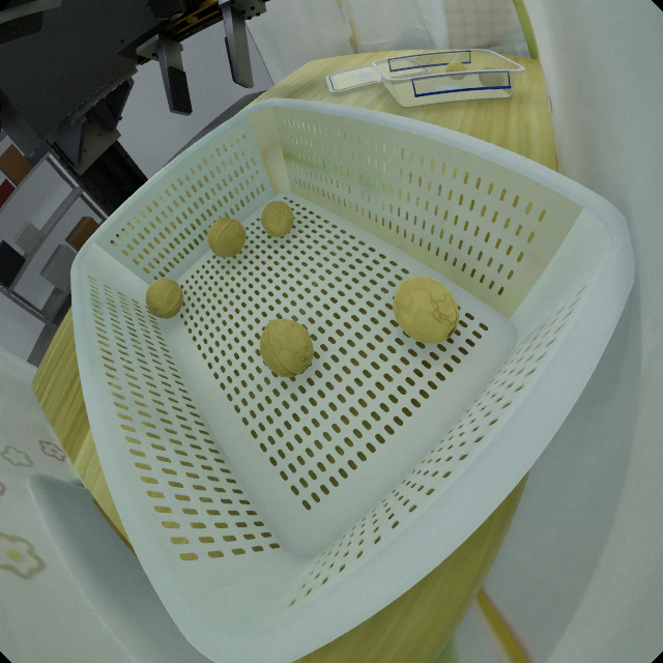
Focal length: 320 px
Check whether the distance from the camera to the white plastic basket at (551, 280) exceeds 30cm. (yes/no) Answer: No.
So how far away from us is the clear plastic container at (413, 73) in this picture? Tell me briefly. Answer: It's roughly 40.5cm from the lens.
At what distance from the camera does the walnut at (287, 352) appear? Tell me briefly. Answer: Looks like 19.0cm.
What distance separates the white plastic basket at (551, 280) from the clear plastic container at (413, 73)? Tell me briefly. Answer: Approximately 48.9cm.
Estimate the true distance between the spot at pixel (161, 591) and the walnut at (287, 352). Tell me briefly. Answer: Estimated: 14.5cm.
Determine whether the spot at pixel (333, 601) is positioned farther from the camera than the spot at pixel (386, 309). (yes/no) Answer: No.
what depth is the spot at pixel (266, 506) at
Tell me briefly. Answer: Its depth is about 17.7cm.
